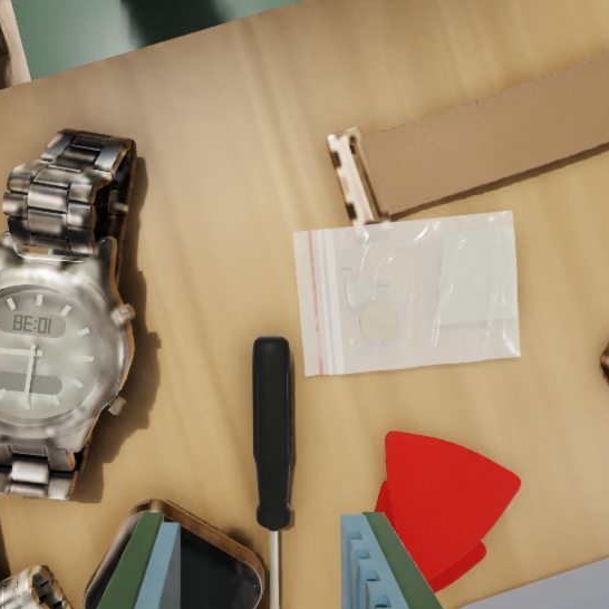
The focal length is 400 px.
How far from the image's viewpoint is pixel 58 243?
0.084 metres

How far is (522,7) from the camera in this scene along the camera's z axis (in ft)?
0.378

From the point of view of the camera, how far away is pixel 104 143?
9.0 cm

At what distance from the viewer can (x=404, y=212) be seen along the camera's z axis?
0.117 meters

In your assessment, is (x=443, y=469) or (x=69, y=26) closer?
(x=443, y=469)

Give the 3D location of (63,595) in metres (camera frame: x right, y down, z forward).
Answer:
(-0.069, 0.078, 0.116)

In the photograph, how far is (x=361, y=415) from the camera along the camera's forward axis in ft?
0.403

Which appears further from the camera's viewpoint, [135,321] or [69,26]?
[69,26]

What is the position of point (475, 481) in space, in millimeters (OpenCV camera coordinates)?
(43, 45, 127)

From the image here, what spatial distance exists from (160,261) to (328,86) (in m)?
0.069

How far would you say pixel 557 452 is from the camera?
133 mm

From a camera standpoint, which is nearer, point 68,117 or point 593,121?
point 68,117

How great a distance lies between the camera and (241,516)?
121 millimetres

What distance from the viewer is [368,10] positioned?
10.8 cm

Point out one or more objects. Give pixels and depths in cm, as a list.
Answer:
- silver digital watch (69, 341): 8.7 cm
- small clear zip bag (368, 296): 11.2 cm
- black handled small screwdriver (273, 451): 10.9 cm
- red pick (450, 501): 12.6 cm

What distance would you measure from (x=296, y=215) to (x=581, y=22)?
0.099 meters

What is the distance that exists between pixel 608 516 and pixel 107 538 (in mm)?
139

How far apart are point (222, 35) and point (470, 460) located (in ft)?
0.450
